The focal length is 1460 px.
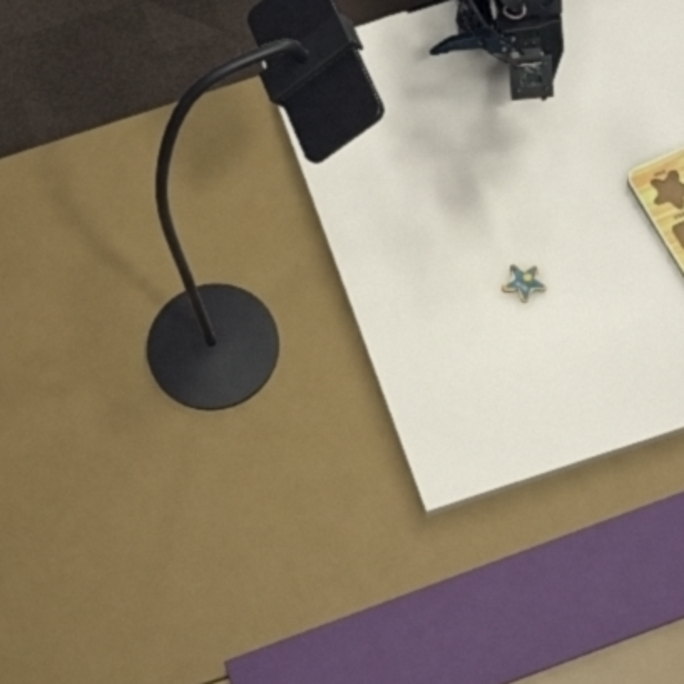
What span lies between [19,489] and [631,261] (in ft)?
2.196

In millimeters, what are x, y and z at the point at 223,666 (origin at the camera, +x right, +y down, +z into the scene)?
(-114, 311, 1405)

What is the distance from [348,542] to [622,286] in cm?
38.2

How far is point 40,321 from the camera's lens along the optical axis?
1.547 meters

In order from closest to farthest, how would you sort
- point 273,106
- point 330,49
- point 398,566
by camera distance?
1. point 330,49
2. point 398,566
3. point 273,106

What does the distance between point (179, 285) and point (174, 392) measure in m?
0.125

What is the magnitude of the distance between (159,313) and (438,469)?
339mm

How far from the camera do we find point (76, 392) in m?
1.515

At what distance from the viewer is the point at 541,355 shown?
148.0 cm

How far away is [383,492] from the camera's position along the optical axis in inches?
57.42

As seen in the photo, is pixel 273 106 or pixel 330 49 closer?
pixel 330 49

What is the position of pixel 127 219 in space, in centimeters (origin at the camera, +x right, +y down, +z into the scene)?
(-23.5, -13.4, 158.6)

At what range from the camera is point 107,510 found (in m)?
1.467

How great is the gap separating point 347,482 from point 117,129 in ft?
1.601

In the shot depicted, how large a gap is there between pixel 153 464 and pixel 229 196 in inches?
12.27

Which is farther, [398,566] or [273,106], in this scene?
[273,106]

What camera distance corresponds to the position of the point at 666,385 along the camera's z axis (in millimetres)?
1461

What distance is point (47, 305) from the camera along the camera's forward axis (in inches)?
61.17

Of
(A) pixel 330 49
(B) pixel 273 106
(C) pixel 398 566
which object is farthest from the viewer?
(B) pixel 273 106

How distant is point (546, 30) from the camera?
147.8 centimetres

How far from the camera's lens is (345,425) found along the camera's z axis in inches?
58.50

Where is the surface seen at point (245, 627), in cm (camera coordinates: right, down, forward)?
(-9.4, 27.6, 141.7)
